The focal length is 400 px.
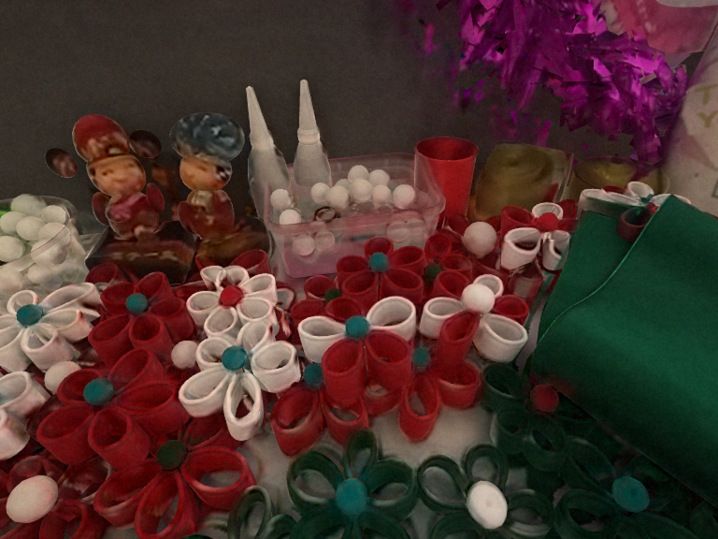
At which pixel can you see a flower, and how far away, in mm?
(327,333), 172 mm

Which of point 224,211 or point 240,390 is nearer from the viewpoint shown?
point 240,390

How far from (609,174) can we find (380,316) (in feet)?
0.65

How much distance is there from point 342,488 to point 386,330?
0.190 feet

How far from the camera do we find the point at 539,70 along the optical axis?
22.4 centimetres

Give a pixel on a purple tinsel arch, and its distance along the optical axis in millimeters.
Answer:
(542,53), 220 millimeters

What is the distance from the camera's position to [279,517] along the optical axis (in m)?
0.13

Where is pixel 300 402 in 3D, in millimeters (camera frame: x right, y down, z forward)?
(-24, 54, 164)

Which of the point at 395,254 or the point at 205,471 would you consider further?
the point at 395,254

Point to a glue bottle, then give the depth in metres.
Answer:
(277, 173), 0.250 metres

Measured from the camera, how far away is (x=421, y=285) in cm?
18.2

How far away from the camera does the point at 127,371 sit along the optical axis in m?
0.17

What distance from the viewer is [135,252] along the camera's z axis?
229mm

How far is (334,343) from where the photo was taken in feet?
0.51

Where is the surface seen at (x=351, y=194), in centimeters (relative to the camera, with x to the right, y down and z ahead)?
(-0.5, -4.5, 23.8)

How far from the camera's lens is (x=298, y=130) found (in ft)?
0.80

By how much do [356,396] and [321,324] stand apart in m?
0.03

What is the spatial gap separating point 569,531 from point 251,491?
0.10 metres

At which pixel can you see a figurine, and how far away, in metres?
(126, 207), 0.227 metres

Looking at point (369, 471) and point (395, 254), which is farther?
point (395, 254)

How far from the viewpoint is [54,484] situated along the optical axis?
5.36 inches
